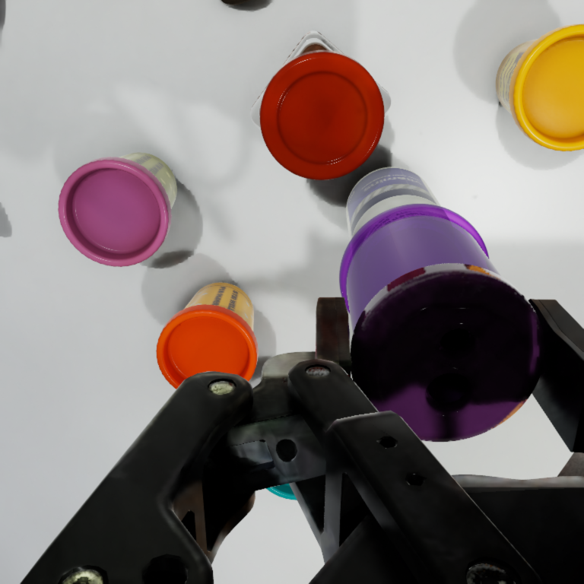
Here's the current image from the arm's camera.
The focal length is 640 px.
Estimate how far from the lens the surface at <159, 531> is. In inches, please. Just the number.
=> 3.4
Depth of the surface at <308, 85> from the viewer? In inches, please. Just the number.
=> 8.7
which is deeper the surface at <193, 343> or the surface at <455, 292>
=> surface at <193, 343>
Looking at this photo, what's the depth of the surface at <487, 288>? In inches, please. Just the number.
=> 5.6
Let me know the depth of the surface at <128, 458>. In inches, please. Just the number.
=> 4.0
